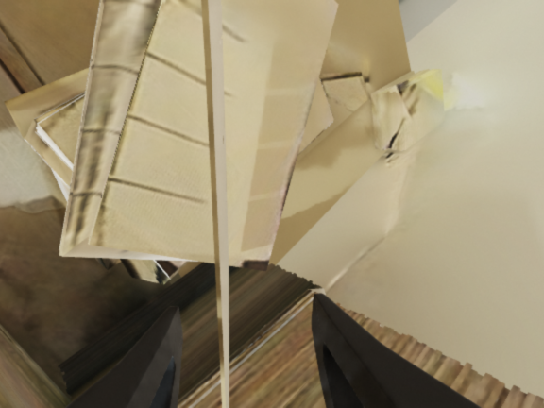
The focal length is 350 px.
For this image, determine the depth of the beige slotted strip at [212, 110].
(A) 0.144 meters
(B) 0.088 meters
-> (B) 0.088 meters
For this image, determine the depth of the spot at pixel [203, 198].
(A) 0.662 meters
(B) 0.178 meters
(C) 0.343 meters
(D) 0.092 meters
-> (C) 0.343 meters
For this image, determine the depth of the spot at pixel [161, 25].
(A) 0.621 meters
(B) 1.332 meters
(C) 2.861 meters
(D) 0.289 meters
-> (D) 0.289 meters
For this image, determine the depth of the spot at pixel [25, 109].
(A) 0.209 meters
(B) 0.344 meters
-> (B) 0.344 meters
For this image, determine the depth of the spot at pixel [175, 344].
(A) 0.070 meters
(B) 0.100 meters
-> (B) 0.100 meters
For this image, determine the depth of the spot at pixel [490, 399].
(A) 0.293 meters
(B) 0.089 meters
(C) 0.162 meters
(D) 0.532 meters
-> (A) 0.293 meters
